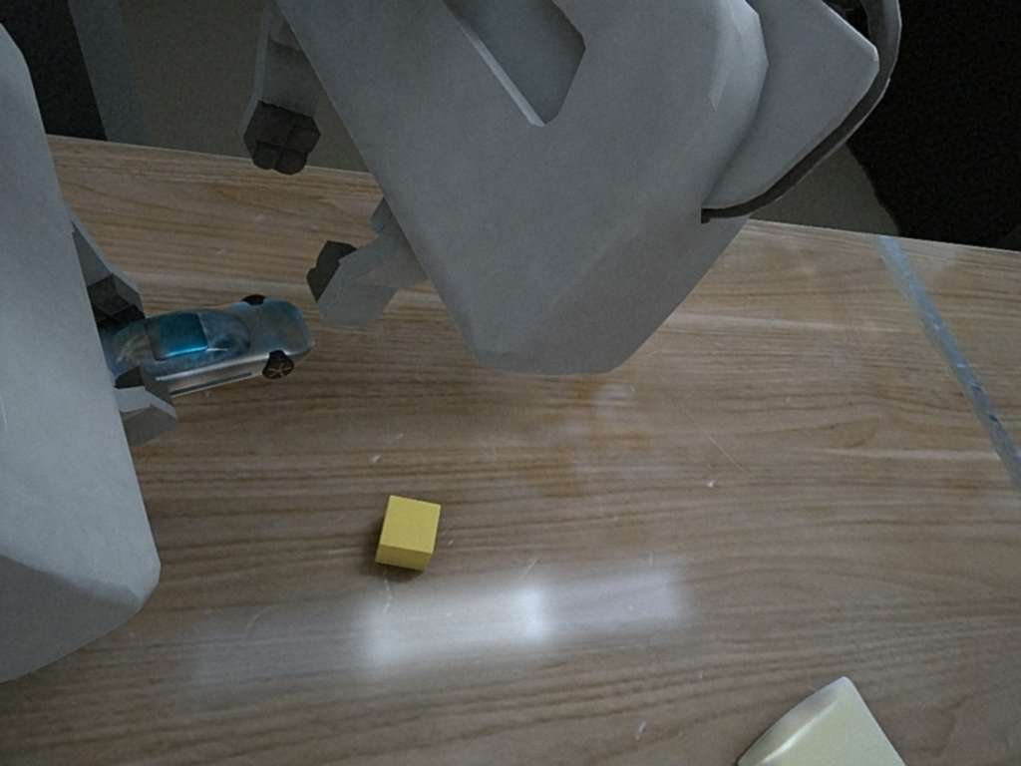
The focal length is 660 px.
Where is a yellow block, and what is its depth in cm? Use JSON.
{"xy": [410, 522], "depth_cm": 30.8}
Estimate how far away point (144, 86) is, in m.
1.72
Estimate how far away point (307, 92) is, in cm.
21.0
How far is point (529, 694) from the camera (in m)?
0.30
